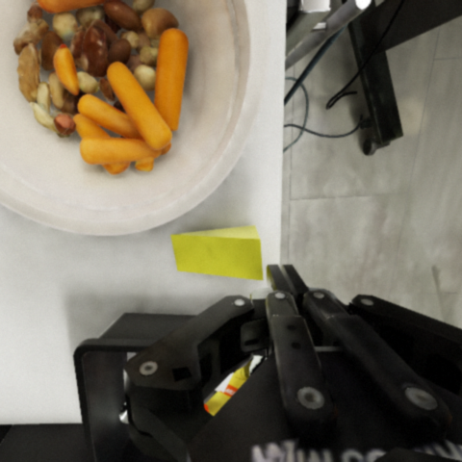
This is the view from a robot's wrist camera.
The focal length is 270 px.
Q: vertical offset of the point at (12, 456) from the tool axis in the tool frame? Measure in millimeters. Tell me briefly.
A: The gripper should go 178 millimeters down.
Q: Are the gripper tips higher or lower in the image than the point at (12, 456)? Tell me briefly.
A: The gripper tips are higher in the image.
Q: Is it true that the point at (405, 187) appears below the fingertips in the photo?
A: No.
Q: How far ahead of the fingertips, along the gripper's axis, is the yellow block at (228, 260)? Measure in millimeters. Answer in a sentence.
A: Projected onto the approach axis, the distance from the fingertips to the yellow block at (228, 260) comes to 20 millimeters.
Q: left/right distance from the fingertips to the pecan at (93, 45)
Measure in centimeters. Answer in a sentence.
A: The off-center distance of the pecan at (93, 45) from the gripper centerline is 10.1 centimeters left.
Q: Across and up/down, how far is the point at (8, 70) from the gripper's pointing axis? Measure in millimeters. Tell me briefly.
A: The gripper should go 149 millimeters left and 117 millimeters up.
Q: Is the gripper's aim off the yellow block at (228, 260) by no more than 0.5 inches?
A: No.
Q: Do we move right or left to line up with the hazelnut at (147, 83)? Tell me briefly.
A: The hazelnut at (147, 83) is positioned to the gripper's left.
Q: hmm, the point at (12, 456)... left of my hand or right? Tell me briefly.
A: The point at (12, 456) is positioned to the gripper's left.
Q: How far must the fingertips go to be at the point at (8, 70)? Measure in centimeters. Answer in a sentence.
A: Distance from the claw tips to the point at (8, 70) is estimated at 19.0 centimeters.
